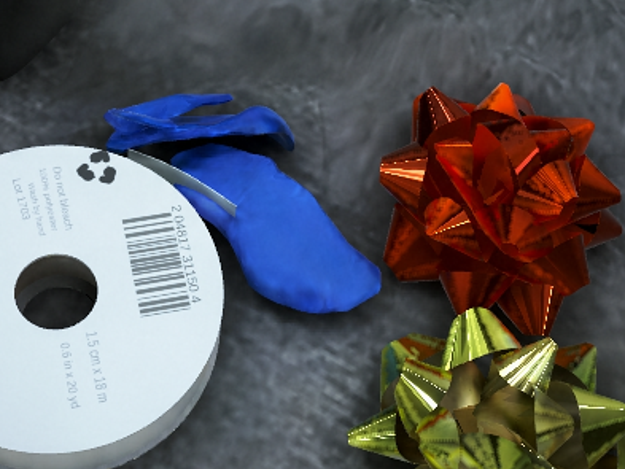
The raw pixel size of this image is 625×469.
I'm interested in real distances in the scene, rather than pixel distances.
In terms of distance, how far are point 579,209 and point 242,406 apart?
0.10 metres

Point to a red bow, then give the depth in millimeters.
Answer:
(496, 237), 367 millimeters

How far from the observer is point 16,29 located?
0.38 metres

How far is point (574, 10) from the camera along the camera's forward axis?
433 mm

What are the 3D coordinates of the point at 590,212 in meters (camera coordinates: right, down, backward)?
(0.073, -0.006, -0.381)

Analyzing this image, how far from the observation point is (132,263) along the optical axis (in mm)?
361

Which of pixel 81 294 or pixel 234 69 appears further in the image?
pixel 234 69

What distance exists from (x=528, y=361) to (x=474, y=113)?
7.6 centimetres

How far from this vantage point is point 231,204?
1.224 ft

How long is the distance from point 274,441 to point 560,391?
0.238 feet

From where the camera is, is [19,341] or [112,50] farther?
[112,50]

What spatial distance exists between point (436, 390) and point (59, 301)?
0.10 metres

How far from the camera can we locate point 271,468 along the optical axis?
14.24 inches

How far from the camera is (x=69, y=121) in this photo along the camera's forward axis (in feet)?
1.31

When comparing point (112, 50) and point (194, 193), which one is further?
point (112, 50)

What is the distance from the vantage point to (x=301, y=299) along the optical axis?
37.3 centimetres

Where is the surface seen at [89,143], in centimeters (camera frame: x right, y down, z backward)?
(-6.1, -2.5, -39.7)

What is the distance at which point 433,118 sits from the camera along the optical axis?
0.38 meters
